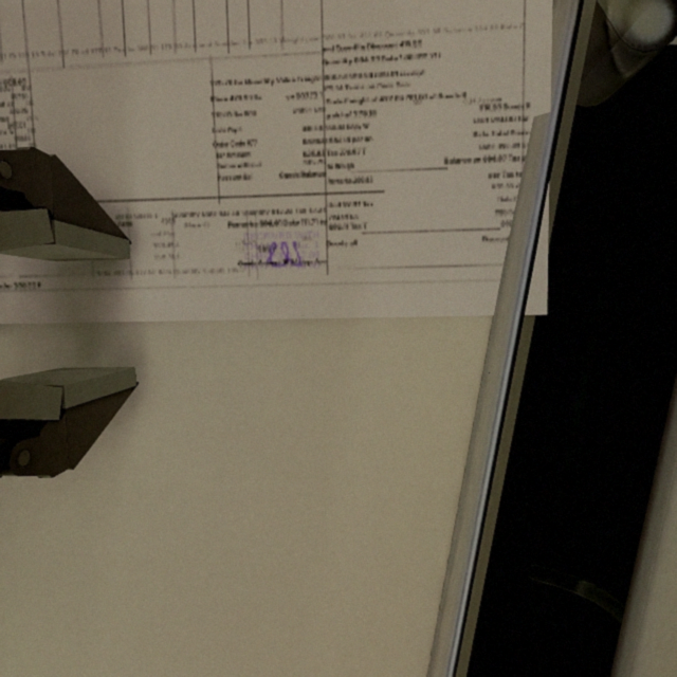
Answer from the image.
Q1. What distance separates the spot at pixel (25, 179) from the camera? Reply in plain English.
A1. From where the picture was taken, the spot at pixel (25, 179) is about 110 millimetres away.

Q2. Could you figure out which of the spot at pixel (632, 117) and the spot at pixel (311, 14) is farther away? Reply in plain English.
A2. Between the spot at pixel (632, 117) and the spot at pixel (311, 14), the object deeper in the scene is the spot at pixel (632, 117).

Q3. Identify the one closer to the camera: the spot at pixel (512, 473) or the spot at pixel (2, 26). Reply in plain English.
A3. Weighing the spot at pixel (512, 473) against the spot at pixel (2, 26) for camera distance, the nearer is the spot at pixel (2, 26).

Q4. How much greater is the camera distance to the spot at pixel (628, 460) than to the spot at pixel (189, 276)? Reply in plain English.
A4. Relative to the spot at pixel (189, 276), the spot at pixel (628, 460) is further back by 149 millimetres.

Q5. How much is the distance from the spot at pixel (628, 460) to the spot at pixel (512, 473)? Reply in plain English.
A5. The distance of the spot at pixel (628, 460) from the spot at pixel (512, 473) is about 75 millimetres.

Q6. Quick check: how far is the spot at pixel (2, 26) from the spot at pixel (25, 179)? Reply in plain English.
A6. The spot at pixel (25, 179) lies at a distance from the spot at pixel (2, 26) of about 93 millimetres.

